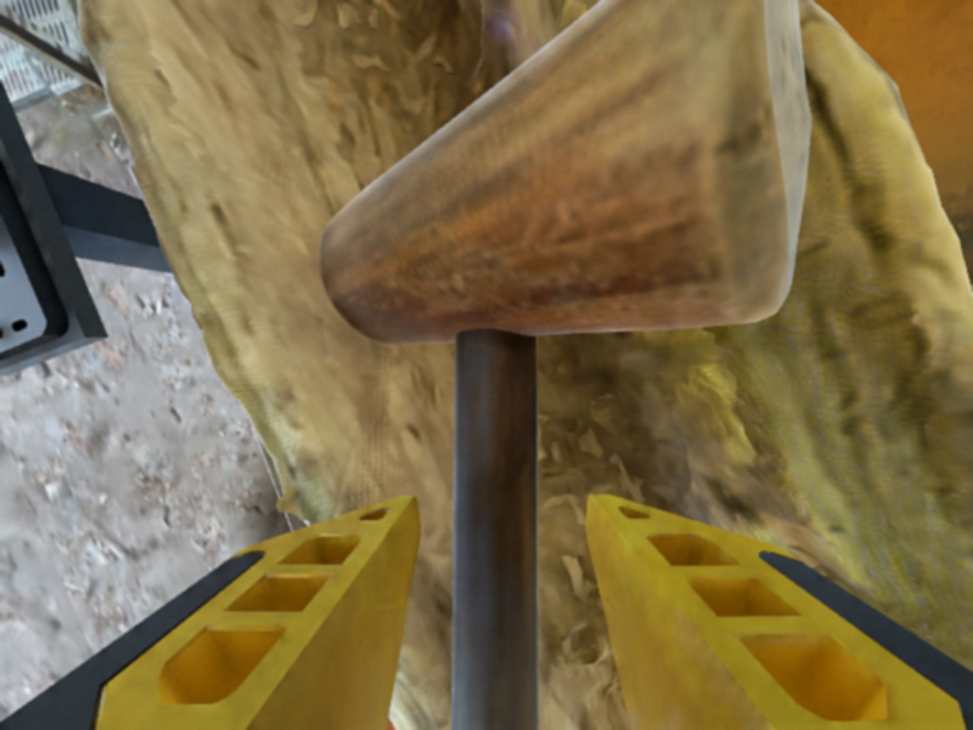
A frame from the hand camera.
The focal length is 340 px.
> Is the point at (x=69, y=204) less than 20 centimeters from the gripper's fingertips?
No.
> Sideways move to line up with the point at (x=315, y=312), please. (Unit: cm) Just the number. Count left as positive.
6.6
> Which side of the fingers is the point at (x=798, y=441) on, and how far over in cm? Just the number. Count left as positive.
-8.2
> Which way, up or down in the wrist camera picture, should the jaws move so they point straight at the point at (x=315, y=312)?
up
